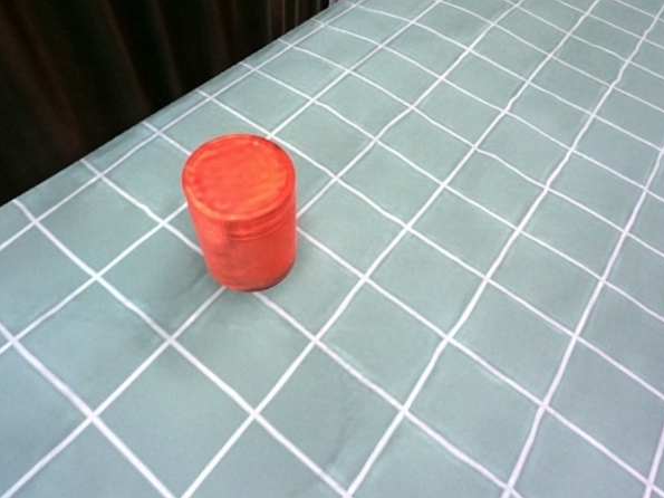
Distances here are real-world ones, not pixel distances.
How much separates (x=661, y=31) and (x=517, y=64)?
141 millimetres

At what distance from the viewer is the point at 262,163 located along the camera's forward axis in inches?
6.30

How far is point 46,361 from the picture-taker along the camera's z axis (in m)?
0.171

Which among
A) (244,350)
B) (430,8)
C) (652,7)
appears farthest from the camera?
(652,7)

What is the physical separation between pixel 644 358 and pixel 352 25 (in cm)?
26.9

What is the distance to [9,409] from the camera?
16.1 cm

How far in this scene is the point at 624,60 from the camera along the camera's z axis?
309 millimetres

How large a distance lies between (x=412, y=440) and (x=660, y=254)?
168mm

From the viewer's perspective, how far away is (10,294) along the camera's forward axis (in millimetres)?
183

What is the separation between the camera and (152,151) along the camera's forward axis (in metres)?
0.231

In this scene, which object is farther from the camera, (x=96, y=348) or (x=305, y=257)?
(x=305, y=257)

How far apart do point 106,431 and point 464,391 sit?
138 millimetres

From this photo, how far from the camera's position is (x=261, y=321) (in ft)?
0.619

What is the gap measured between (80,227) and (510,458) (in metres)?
0.210

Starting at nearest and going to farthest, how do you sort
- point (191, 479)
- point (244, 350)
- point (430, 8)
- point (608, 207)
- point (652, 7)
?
point (191, 479) < point (244, 350) < point (608, 207) < point (430, 8) < point (652, 7)

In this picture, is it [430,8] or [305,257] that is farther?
[430,8]

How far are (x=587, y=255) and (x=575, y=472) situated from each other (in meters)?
0.106

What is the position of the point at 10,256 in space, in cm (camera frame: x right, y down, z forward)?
(-14.1, 0.3, 19.3)

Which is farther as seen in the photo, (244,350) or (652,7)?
(652,7)

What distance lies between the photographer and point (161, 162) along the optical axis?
22.7 centimetres

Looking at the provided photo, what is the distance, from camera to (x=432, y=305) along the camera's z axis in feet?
0.649

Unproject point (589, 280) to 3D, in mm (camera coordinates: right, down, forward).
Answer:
(126, 16, 211)

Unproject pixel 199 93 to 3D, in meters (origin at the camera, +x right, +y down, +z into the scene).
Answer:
(-0.078, -0.092, 0.257)
